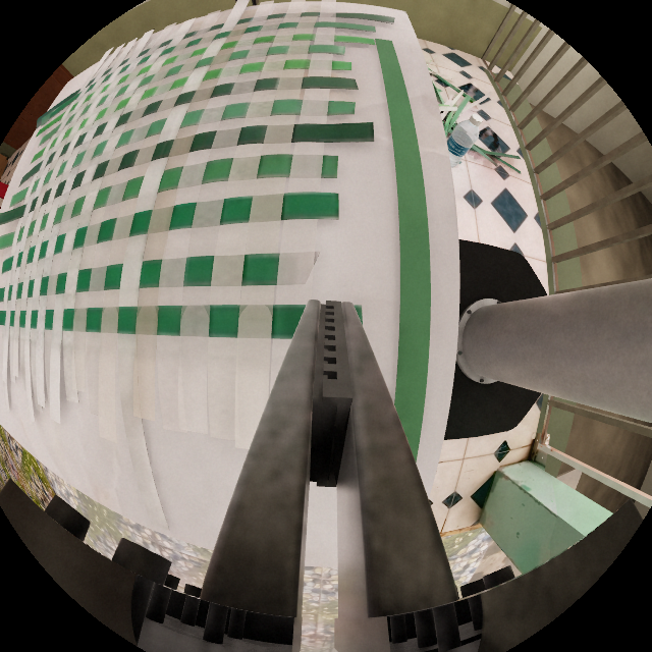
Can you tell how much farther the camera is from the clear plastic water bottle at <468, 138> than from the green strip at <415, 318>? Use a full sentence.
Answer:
The extra depth of the clear plastic water bottle at <468, 138> over the green strip at <415, 318> is 33.3 centimeters.
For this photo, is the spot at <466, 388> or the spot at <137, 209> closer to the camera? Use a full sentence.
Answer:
Of the spot at <466, 388> and the spot at <137, 209>, nearest the camera position is the spot at <137, 209>.
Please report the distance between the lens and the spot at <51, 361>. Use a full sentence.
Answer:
Looking through the camera, the spot at <51, 361> is about 11.9 centimeters away.
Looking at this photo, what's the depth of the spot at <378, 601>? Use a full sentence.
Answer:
Looking through the camera, the spot at <378, 601> is about 1.1 centimeters away.
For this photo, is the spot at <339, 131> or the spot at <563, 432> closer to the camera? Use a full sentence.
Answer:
In the depth comparison of the spot at <339, 131> and the spot at <563, 432>, the closer one is the spot at <339, 131>.
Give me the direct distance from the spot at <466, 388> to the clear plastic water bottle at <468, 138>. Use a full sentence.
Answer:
The estimated distance from the clear plastic water bottle at <468, 138> to the spot at <466, 388> is 64.2 centimeters.
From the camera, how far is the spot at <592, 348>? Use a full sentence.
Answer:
The camera is separated from the spot at <592, 348> by 18.9 centimeters.
